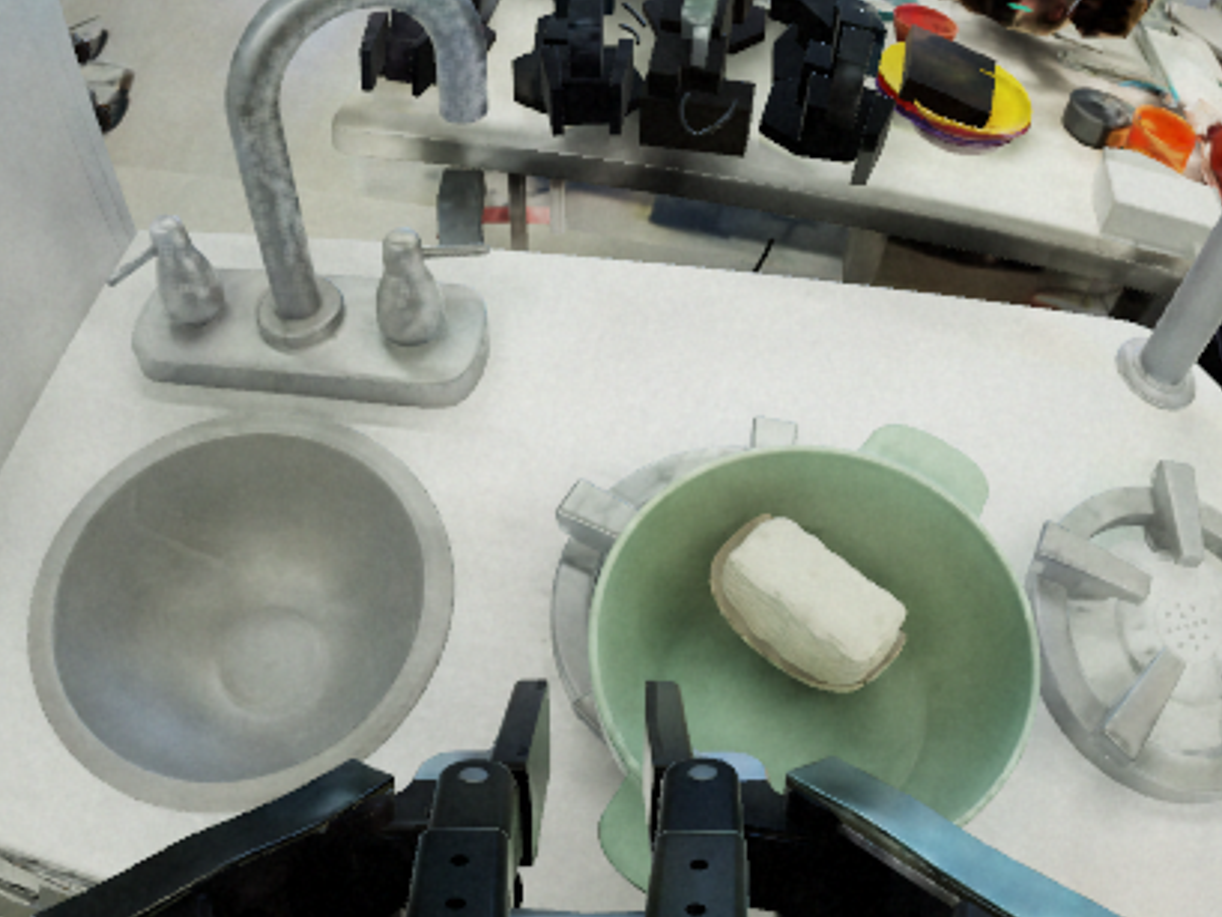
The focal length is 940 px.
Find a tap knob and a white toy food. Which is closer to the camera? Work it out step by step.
Tap knob: at (171, 240), depth ≈ 33.9 cm
White toy food: at (760, 595), depth ≈ 25.3 cm
Compare the depths: 25.3 < 33.9
Answer: white toy food
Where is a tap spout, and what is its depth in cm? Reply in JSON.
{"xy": [467, 82], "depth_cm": 33.0}
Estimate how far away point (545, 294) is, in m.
0.413
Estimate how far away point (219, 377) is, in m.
0.366
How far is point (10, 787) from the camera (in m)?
0.257
